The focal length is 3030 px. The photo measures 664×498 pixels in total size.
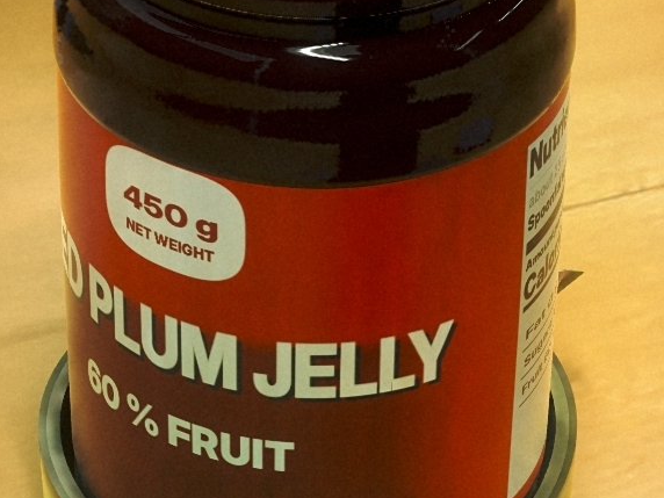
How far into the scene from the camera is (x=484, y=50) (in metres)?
0.386

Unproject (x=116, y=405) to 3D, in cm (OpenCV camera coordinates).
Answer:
(-3.0, 2.2, 42.5)

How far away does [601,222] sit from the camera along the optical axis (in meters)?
0.542

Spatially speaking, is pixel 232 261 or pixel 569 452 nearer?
pixel 232 261

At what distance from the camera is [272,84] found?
0.380m

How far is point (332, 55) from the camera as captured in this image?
1.245ft

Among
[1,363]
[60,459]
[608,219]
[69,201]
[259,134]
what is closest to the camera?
[259,134]

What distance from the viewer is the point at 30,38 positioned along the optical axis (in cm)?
58.7

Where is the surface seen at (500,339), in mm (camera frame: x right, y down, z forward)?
(23, 12, 416)

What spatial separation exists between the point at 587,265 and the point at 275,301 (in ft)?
0.473

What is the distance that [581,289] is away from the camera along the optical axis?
0.527 m

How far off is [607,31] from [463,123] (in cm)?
21.0

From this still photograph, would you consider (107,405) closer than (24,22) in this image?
Yes

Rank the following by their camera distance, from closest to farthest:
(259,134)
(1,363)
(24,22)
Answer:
(259,134) → (1,363) → (24,22)

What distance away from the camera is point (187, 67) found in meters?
0.383

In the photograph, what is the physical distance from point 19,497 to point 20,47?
130 mm

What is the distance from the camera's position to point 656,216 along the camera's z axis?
0.544m

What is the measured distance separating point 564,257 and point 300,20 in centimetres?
16.5

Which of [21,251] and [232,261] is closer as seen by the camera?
[232,261]

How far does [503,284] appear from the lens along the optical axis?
1.346 feet

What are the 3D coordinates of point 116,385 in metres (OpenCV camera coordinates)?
(-0.030, 0.019, 0.422)

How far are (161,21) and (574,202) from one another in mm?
176

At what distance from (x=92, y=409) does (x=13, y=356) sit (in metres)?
0.080
